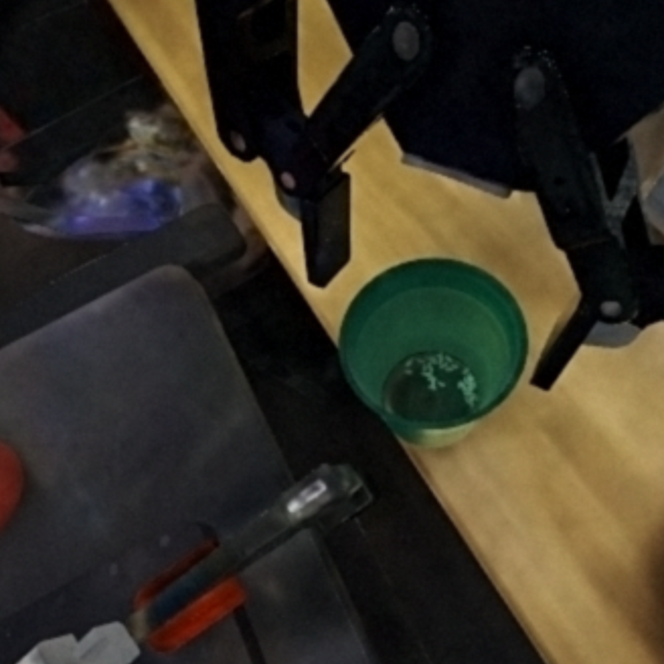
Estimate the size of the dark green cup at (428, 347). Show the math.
Actual size ≈ 7.4 cm
Endpoints: (370, 406), (497, 279)
Size in the image = √((497 − 370)² + (406 − 279)²) = 180 px
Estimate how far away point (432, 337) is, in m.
0.241
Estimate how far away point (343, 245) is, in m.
0.171
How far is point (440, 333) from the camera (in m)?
0.236
